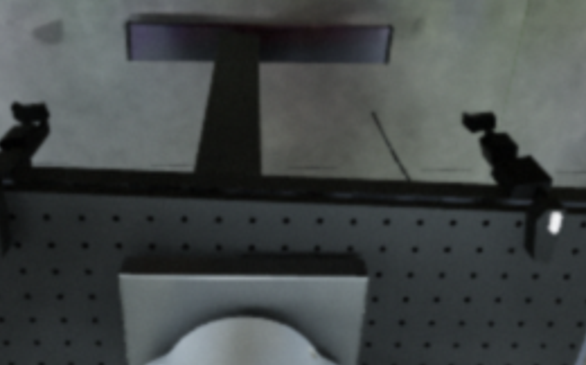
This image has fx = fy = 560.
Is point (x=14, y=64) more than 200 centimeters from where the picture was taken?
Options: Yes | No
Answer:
No
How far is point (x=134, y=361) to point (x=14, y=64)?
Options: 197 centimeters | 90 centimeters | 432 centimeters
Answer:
90 centimeters
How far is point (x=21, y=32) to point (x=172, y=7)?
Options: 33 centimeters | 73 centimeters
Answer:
33 centimeters
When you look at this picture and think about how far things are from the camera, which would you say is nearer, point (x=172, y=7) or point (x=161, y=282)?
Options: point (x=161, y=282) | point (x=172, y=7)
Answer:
point (x=161, y=282)
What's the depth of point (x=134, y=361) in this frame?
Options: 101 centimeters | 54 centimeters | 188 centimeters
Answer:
54 centimeters
